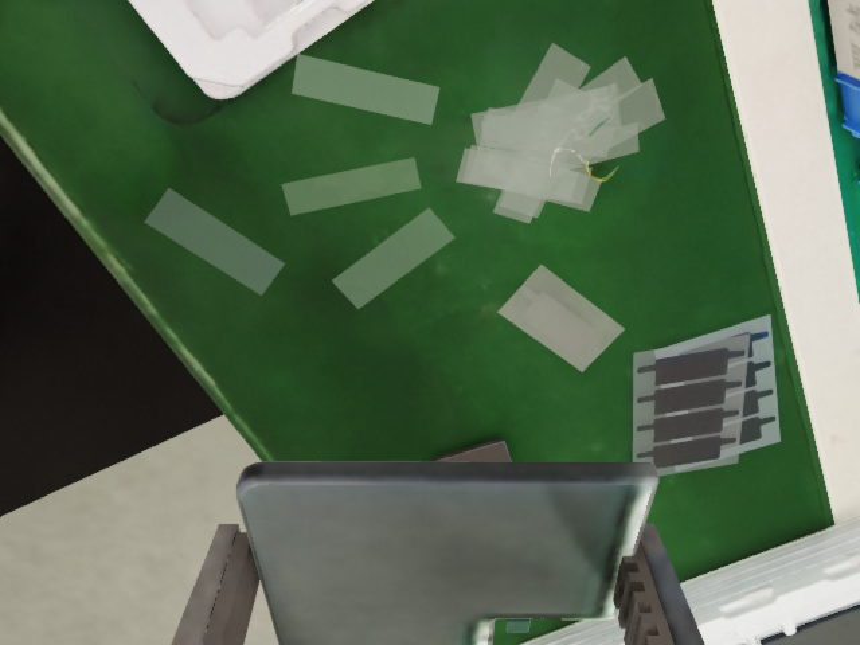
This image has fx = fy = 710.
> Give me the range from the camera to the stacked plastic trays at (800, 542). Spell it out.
nineteen inches
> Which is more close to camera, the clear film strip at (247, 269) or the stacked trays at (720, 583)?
the clear film strip
